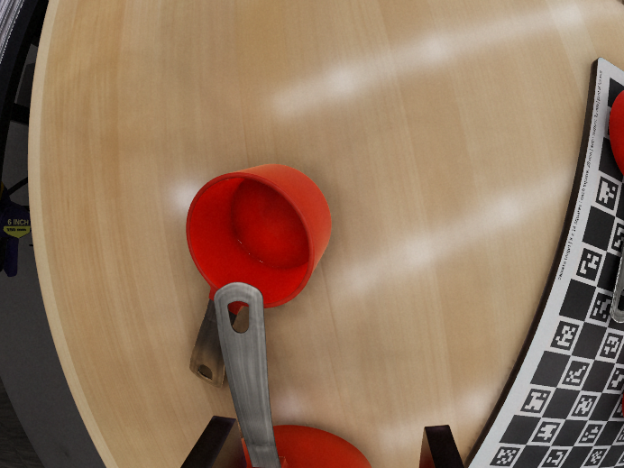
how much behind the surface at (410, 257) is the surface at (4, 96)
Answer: 4.3 inches
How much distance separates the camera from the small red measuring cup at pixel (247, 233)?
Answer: 6.3 inches
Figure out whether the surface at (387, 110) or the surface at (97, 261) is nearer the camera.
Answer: the surface at (387, 110)
